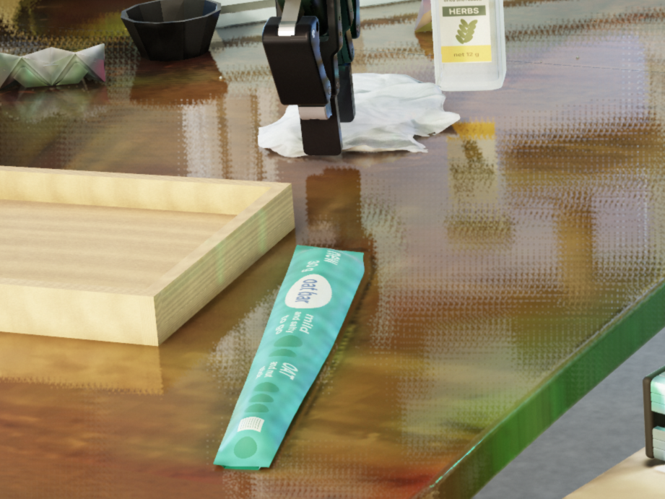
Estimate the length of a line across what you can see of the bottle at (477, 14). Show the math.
Actual size ≈ 4.7 cm
Edges: (431, 17), (503, 13)
Size in the image = √((503 − 431)² + (17 − 13)²) = 72 px
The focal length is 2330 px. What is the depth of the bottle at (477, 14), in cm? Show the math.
Depth = focal length × actual size / size in the image = 2330 × 4.7 / 72 = 152.1 cm
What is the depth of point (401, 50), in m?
1.58
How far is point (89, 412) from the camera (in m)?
1.04
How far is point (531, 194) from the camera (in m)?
1.27
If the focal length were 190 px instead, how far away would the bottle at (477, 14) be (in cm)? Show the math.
Depth = focal length × actual size / size in the image = 190 × 4.7 / 72 = 12.4 cm
